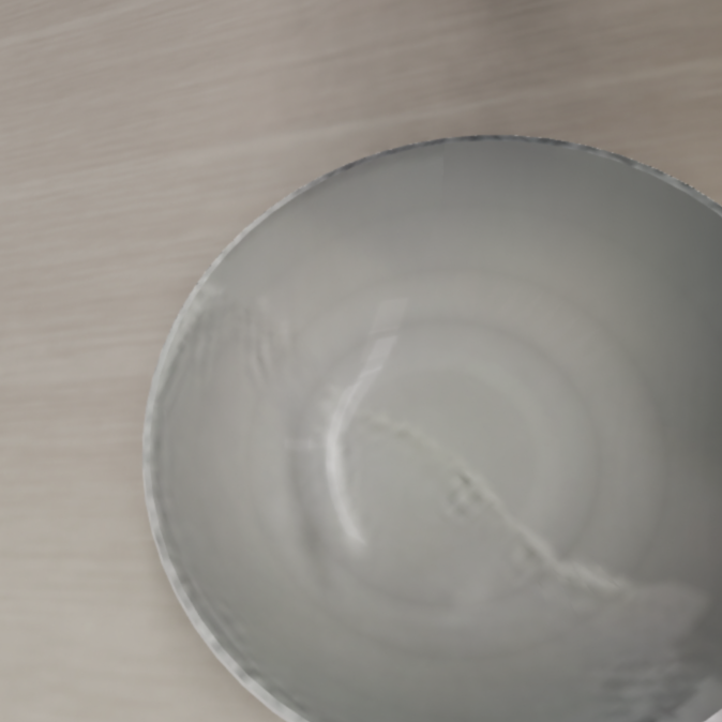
Depth estimate for pixel (447,656), please. Give it in millimeters. Answer in JSON.
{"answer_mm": 115}
From the camera's point of view, is pixel (28,320) or pixel (603,703) farther away? Answer in JSON.
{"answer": "pixel (28,320)"}
Tell me which of pixel (432,15) and pixel (344,253) sits nearer to the lens. Answer in JSON.
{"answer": "pixel (344,253)"}
Relative to the camera, is pixel (500,30) nearer than pixel (281,211)? Answer in JSON.
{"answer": false}
how far is pixel (28,320) from pixel (432,15) in real life
Give it in millimeters. Answer in JSON.
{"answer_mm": 191}
I want to know how far pixel (603,703) is from pixel (281,211). Give it in millimeters. Answer in JSON.
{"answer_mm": 117}
